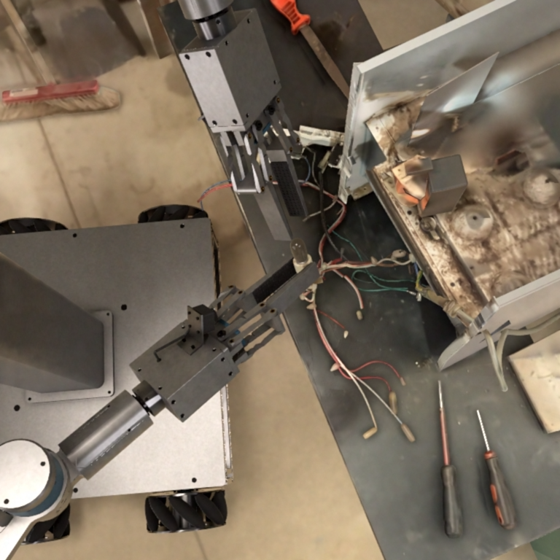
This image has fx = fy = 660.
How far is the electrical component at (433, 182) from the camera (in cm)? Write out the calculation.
Actual span ≈ 7.1 cm
Edges: (391, 194), (465, 174)
Span in the image = √((465 - 391)² + (194 - 174)²) = 77 px
Distance from the camera = focal length · actual span / span in the image = 660 · 7.1 / 77 = 60.9 cm
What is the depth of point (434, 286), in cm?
67.0
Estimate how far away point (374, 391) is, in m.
0.844
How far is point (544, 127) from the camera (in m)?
0.697
